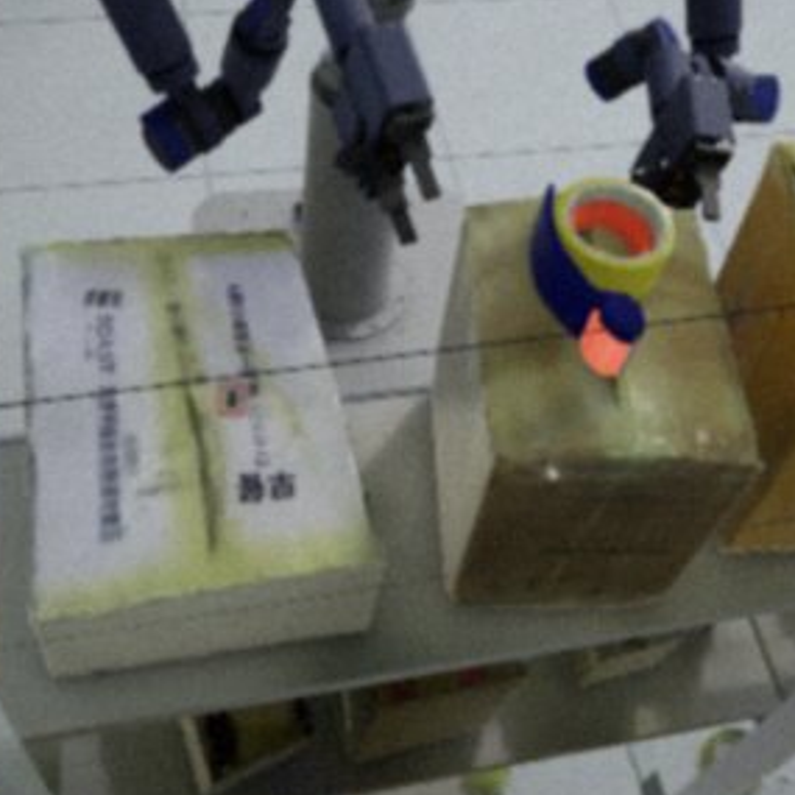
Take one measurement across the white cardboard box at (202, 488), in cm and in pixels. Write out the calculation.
True span ~ 39.2 cm
Edge pixels: (189, 234), (211, 652)
Span in the image = sqrt((211 - 189)**2 + (652 - 234)**2) = 419 px
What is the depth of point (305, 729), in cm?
126.7
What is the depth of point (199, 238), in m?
1.08
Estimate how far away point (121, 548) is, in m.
0.90
